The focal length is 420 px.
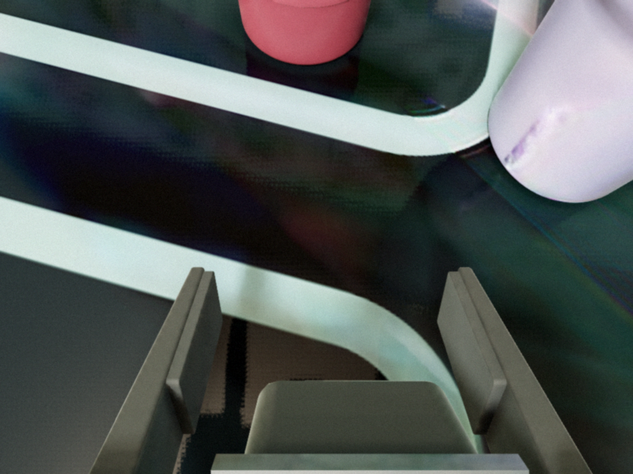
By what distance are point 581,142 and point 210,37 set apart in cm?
18.0

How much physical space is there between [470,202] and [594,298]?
67 millimetres

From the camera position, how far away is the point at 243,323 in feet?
0.565

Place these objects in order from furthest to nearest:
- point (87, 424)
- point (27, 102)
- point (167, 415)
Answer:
point (27, 102) → point (87, 424) → point (167, 415)

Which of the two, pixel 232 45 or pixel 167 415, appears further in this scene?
pixel 232 45

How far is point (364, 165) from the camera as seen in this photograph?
198mm

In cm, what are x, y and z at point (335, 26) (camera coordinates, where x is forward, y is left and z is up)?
(19.2, -0.9, 9.7)

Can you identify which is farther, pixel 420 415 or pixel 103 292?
pixel 103 292

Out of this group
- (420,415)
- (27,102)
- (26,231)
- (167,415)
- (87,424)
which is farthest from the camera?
(27,102)

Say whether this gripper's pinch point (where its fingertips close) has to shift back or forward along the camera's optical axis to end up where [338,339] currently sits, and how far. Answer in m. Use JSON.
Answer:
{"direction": "forward", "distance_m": 0.036}

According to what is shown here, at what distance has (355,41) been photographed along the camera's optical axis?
0.704ft

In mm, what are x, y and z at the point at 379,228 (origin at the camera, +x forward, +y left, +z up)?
(189, -28, 4)

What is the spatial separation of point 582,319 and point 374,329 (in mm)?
90

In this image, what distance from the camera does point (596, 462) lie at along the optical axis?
0.161 metres

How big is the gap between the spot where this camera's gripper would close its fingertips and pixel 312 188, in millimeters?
71

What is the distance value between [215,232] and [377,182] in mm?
77

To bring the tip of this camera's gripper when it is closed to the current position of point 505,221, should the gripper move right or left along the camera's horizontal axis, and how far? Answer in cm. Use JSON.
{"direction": "right", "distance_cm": 8.2}

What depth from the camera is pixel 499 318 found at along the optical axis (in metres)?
0.112

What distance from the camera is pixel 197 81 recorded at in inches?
8.24

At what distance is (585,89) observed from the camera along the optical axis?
14.1 cm

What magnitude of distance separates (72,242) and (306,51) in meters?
0.138

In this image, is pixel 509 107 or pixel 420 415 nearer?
pixel 420 415

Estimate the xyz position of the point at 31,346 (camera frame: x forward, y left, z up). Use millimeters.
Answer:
(165, 112, -43)

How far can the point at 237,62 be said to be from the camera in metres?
0.214

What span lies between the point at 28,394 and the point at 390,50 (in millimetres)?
226

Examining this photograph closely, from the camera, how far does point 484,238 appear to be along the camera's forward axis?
7.45 inches

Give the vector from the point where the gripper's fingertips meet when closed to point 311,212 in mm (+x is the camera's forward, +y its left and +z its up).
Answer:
(53, 7, 30)
